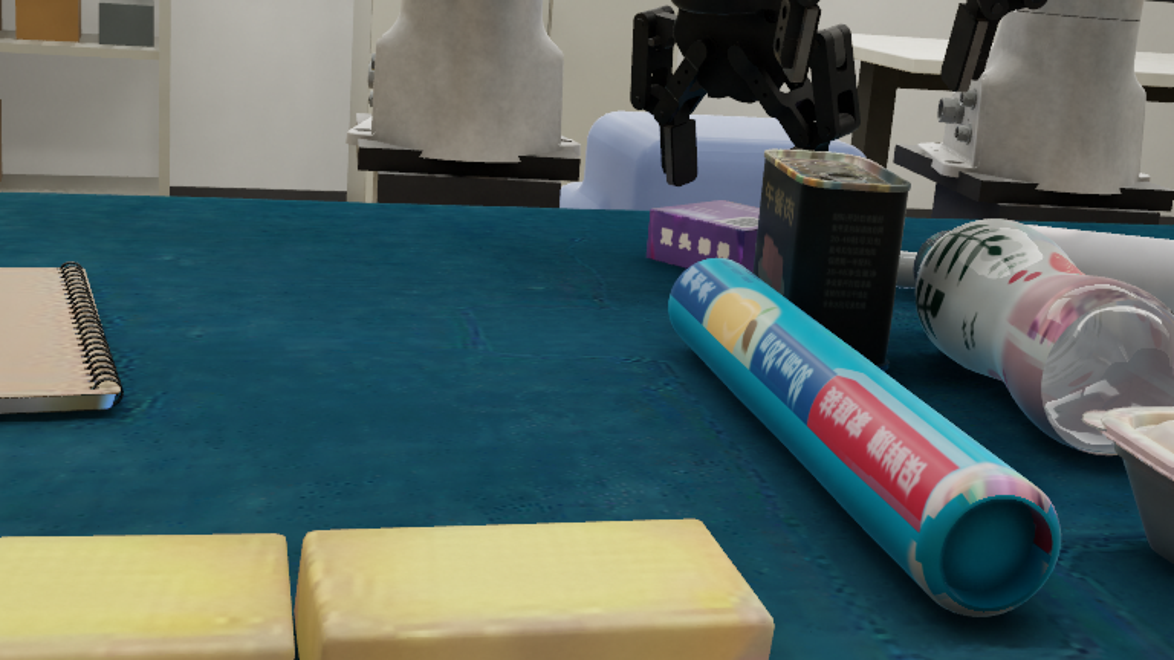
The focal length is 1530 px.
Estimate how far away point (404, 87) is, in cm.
117.1
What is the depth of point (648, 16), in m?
0.89
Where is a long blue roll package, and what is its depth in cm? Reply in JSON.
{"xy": [956, 543], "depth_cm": 44.8}
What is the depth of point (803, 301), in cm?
69.3
